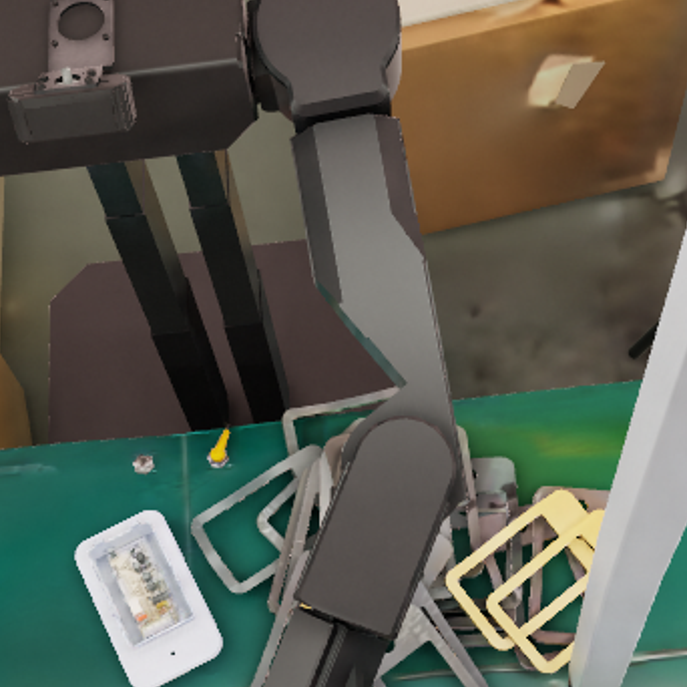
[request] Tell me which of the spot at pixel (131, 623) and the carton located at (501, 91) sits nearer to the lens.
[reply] The spot at pixel (131, 623) is nearer.
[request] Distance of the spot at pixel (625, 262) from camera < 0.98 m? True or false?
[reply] False.
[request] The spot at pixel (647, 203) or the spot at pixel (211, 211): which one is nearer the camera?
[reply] Going with the spot at pixel (211, 211).
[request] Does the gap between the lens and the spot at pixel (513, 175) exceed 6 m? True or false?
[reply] False.
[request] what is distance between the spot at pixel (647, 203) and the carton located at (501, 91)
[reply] Just about 0.46 m.
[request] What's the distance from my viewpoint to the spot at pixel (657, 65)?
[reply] Around 2.18 m.
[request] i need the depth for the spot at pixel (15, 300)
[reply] Estimated at 2.47 m.
